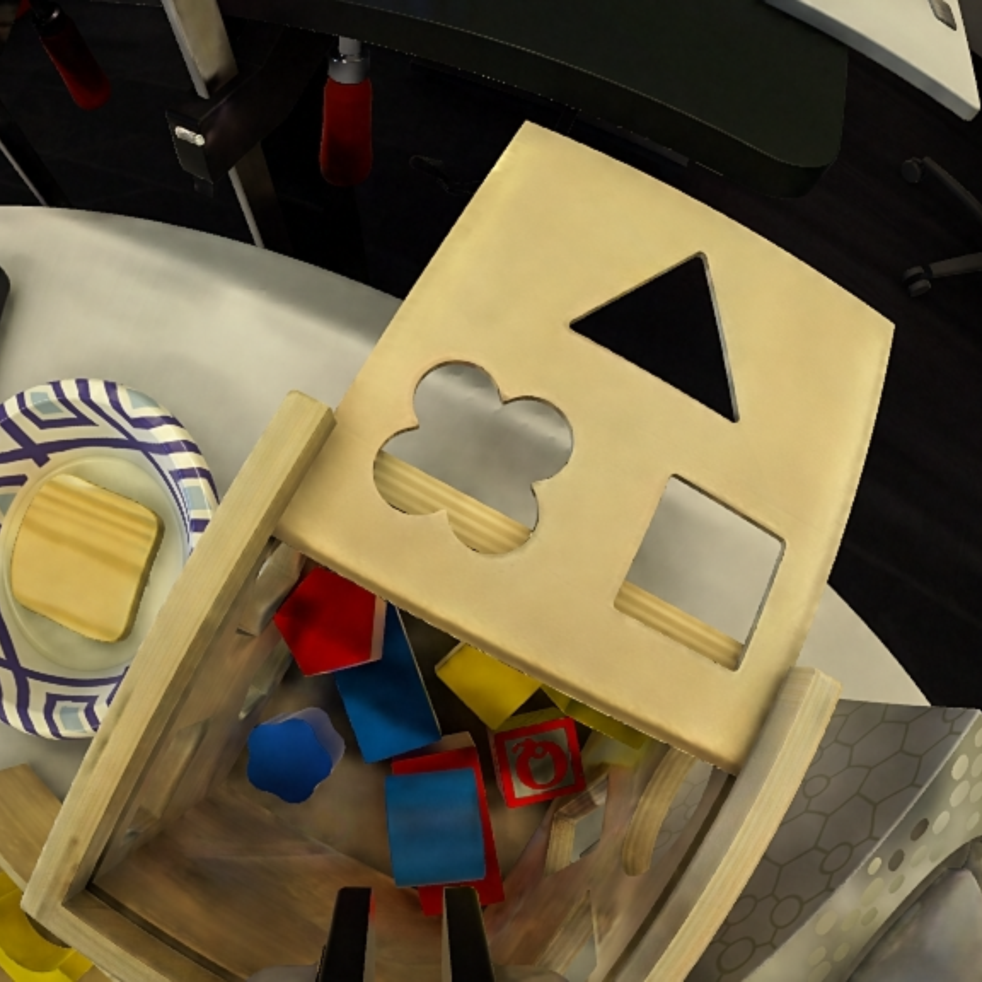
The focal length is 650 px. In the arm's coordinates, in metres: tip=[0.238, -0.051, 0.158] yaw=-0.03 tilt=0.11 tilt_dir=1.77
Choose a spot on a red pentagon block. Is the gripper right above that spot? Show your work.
Red pentagon block: pixel (340, 621)
Spot straight below the gripper: (413, 813)
Offset right in the image ≈ -0.021 m
Offset up in the image ≈ 0.063 m
Image right, in the arm's axes = (cos(yaw), sin(yaw)) = (cos(-0.03), sin(-0.03)) = (1.000, -0.030)
Image up, in the arm's axes = (-sin(yaw), cos(yaw)) = (0.030, 1.000)
Move = offset right * image right + offset up * image up = -0.021 * (1.000, -0.030) + 0.063 * (0.030, 1.000) = (-0.019, 0.064) m
Target = tip + move = (0.238, -0.051) + (-0.019, 0.064) = (0.219, 0.013) m
Length of the move = sqrt((-0.019)^2 + 0.064^2) = 0.067 m
Lined up (within 0.02 m)? 0.067 >= 0.02, so no
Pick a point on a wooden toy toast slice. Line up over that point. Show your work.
Wooden toy toast slice: pixel (53, 566)
Spot straight below the gripper: (413, 813)
Offset right in the image ≈ -0.161 m
Offset up in the image ≈ 0.082 m
Image right, in the arm's axes = (cos(yaw), sin(yaw)) = (cos(-0.03), sin(-0.03)) = (1.000, -0.030)
Image up, in the arm's axes = (-sin(yaw), cos(yaw)) = (0.030, 1.000)
Move = offset right * image right + offset up * image up = -0.161 * (1.000, -0.030) + 0.082 * (0.030, 1.000) = (-0.159, 0.087) m
Target = tip + move = (0.238, -0.051) + (-0.159, 0.087) = (0.079, 0.036) m
Length of the move = sqrt((-0.159)^2 + 0.087^2) = 0.181 m
Already lined up (within 0.02 m)? 0.181 >= 0.02, so no
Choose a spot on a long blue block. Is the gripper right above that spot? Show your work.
Long blue block: pixel (374, 691)
Spot straight below the gripper: (413, 813)
Offset right in the image ≈ -0.014 m
Offset up in the image ≈ 0.040 m
Image right, in the arm's axes = (cos(yaw), sin(yaw)) = (cos(-0.03), sin(-0.03)) = (1.000, -0.030)
Image up, in the arm's axes = (-sin(yaw), cos(yaw)) = (0.030, 1.000)
Move = offset right * image right + offset up * image up = -0.014 * (1.000, -0.030) + 0.040 * (0.030, 1.000) = (-0.013, 0.040) m
Target = tip + move = (0.238, -0.051) + (-0.013, 0.040) = (0.225, -0.011) m
Length of the move = sqrt((-0.013)^2 + 0.040^2) = 0.042 m
Lined up (within 0.02 m)? 0.042 >= 0.02, so no
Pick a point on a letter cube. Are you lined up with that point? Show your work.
Letter cube: pixel (549, 762)
Spot straight below the gripper: (413, 813)
Offset right in the image ≈ 0.049 m
Offset up in the image ≈ 0.012 m
Image right, in the arm's axes = (cos(yaw), sin(yaw)) = (cos(-0.03), sin(-0.03)) = (1.000, -0.030)
Image up, in the arm's axes = (-sin(yaw), cos(yaw)) = (0.030, 1.000)
Move = offset right * image right + offset up * image up = 0.049 * (1.000, -0.030) + 0.012 * (0.030, 1.000) = (0.049, 0.011) m
Target = tip + move = (0.238, -0.051) + (0.049, 0.011) = (0.287, -0.040) m
Length of the move = sqrt(0.049^2 + 0.011^2) = 0.050 m
Lined up (within 0.02 m)? 0.050 >= 0.02, so no
